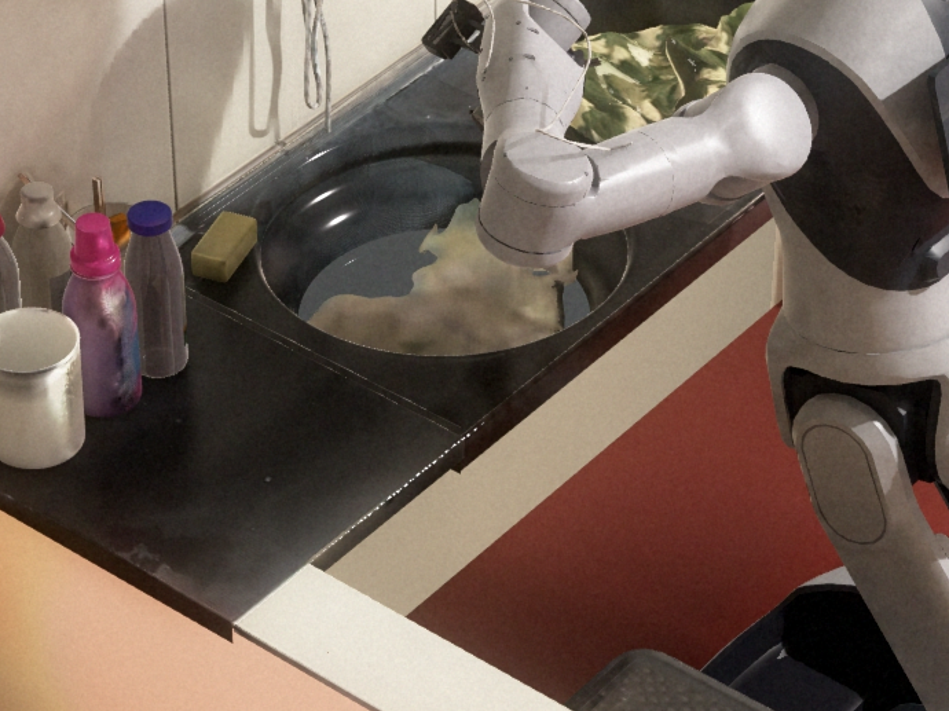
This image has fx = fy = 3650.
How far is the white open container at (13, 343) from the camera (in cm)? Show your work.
Actual size ≈ 17.2 cm
Edge pixels: (24, 308), (34, 468)
Apparent size = sqrt((34 - 24)^2 + (468 - 308)^2) = 160 px
Distance from the camera = focal length * actual size / apparent size = 3650 * 17.2 / 160 = 392.4 cm
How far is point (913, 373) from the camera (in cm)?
404.3
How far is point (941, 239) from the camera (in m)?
4.004
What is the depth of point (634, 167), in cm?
366.8
